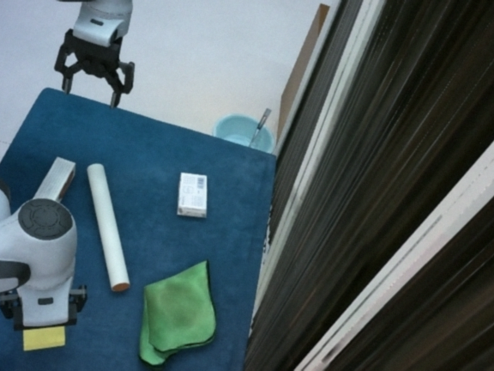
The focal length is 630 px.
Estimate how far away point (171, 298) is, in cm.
126.0
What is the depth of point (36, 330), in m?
1.10
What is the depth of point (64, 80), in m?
1.23
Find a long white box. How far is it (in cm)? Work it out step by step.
Pixel: (51, 189)
Edge pixels: (45, 176), (67, 188)
Apparent size = sqrt((67 - 45)^2 + (188 - 176)^2) = 25 px
Real size ≈ 5.5 cm
Depth = focal length * real size / apparent size = 630 * 5.5 / 25 = 138.6 cm
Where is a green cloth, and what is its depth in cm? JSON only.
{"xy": [189, 302], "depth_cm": 126.7}
